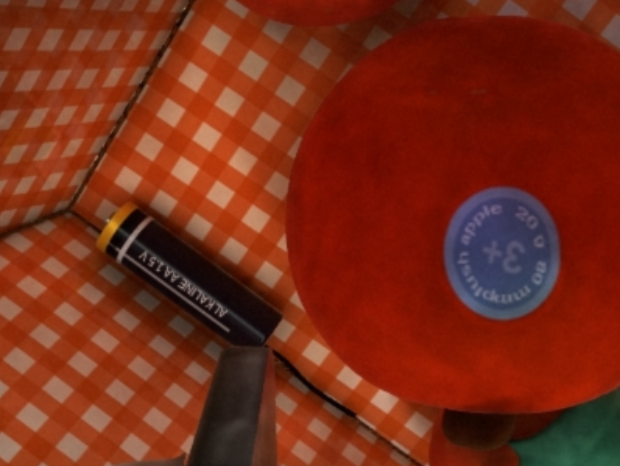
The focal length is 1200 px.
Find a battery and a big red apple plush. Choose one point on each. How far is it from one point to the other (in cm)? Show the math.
Battery: at (120, 229), depth: about 29.8 cm
Big red apple plush: at (480, 271), depth: about 21.5 cm
Gap in the image plane: about 8.2 cm
Depth gap = 29.8 - 21.5 = 8.3 cm
Distance = sqrt(gap in the image plane^2 + depth gap^2) = sqrt(8.2^2 + 8.3^2) = 11.7 cm
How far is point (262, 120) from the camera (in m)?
0.29
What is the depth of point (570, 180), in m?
0.21
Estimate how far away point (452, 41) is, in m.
0.23
